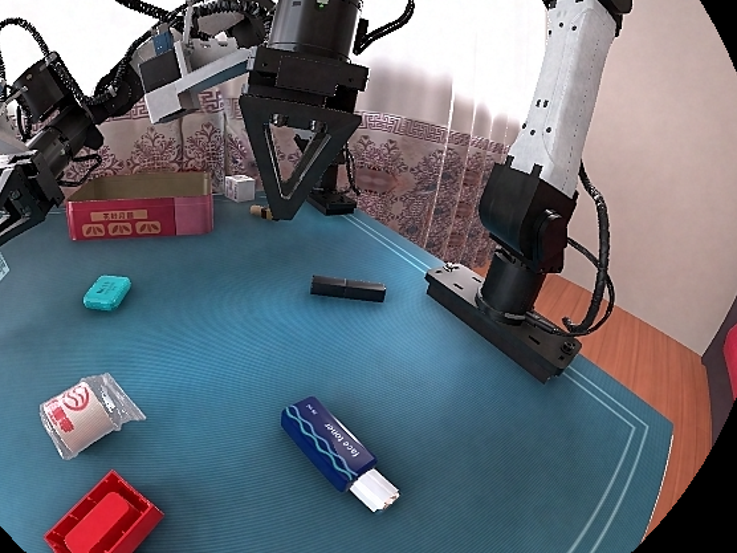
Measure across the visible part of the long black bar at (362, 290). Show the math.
Real span ≈ 4.1 cm
Opposite edges: (348, 289), (385, 293)
Span in the image = √((385 - 348)² + (293 - 289)²) = 37 px
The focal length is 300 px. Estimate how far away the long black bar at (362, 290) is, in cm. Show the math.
Distance from the camera = focal length · real span / span in the image = 300 · 4.1 / 37 = 33.2 cm
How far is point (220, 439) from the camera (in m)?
0.155
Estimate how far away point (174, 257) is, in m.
0.362
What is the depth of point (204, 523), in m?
0.099
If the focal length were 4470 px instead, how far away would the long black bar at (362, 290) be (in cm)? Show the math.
Distance from the camera = focal length · real span / span in the image = 4470 · 4.1 / 37 = 495.3 cm
